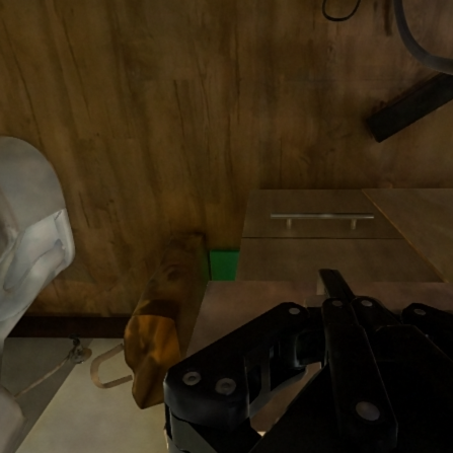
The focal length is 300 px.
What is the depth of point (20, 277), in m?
0.840
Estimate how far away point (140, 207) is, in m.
0.949
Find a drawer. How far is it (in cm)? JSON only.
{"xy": [320, 215], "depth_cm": 57.5}
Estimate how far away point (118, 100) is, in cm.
82.2
